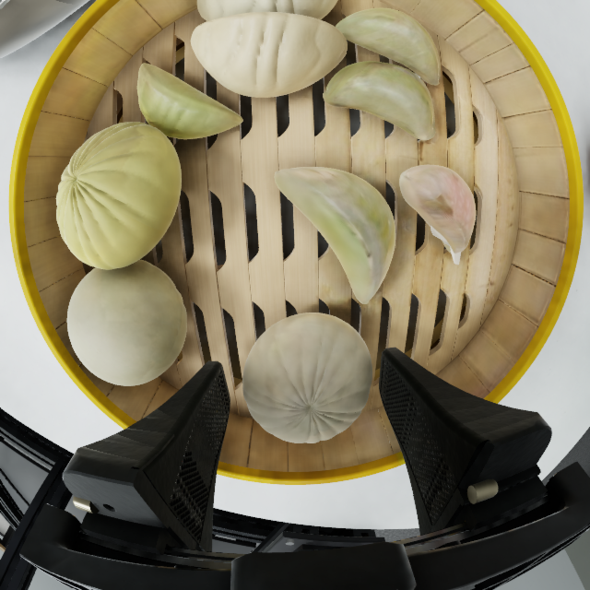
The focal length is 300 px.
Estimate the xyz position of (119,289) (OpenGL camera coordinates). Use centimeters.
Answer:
(-5.9, 0.2, -8.9)

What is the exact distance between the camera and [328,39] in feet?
0.239

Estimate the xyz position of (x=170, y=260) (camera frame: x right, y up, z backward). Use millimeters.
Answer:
(-52, 15, -118)

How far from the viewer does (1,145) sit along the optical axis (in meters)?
0.111

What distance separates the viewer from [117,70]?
0.085 metres

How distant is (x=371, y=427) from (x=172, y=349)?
10.2 cm

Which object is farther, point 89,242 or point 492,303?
point 492,303

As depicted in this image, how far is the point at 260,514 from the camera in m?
0.235

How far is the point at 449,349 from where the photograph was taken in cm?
13.8

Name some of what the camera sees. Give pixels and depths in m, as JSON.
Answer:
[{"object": "white bun", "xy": [298, 380], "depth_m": 0.094}, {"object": "yellow-green bun", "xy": [113, 184], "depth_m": 0.071}, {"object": "pink dumpling", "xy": [422, 182], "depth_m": 0.089}, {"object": "white dumpling", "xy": [295, 61], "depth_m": 0.074}, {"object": "pale green dumpling", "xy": [360, 255], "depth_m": 0.094}]

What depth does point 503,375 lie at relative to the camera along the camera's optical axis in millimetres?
106

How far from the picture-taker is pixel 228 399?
11.7cm

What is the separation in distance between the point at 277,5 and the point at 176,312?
0.115m

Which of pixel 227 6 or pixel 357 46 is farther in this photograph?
pixel 357 46

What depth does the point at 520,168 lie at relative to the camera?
101mm

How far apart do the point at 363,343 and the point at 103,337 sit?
93mm

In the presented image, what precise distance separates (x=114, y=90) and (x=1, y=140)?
11.9cm

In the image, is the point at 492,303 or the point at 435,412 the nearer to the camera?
the point at 435,412
